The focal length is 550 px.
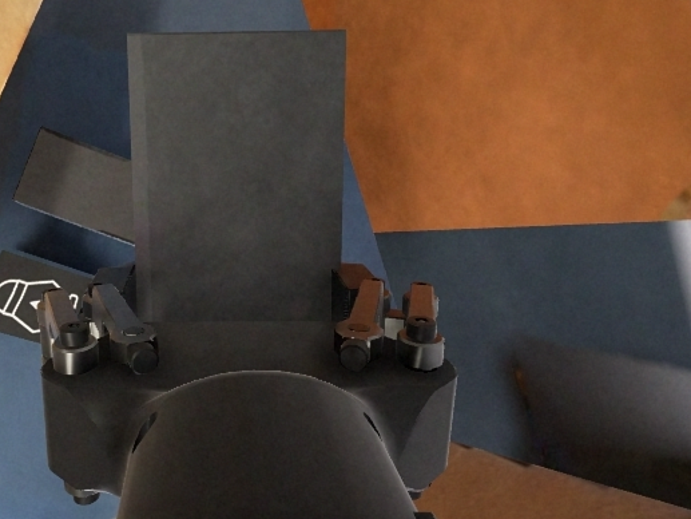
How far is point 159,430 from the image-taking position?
0.088 m

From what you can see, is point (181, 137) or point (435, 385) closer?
point (435, 385)

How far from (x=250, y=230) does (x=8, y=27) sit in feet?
0.872

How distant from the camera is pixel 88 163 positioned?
46.1 centimetres

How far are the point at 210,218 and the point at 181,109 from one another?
1.52 inches

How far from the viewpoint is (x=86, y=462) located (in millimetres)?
107

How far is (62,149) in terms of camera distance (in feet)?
1.469

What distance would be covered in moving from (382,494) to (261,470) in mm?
17

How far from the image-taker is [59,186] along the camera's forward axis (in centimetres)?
44.9

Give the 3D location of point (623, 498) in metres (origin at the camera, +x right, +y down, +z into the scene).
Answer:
(0.231, 0.216, 0.613)

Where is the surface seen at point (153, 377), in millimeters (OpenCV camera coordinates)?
(-43, 25, 113)

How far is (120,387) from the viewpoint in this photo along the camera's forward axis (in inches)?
4.25

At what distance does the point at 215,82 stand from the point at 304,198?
0.050 metres

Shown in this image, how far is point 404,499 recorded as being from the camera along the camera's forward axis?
3.27 inches

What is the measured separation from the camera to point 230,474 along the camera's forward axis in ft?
0.235
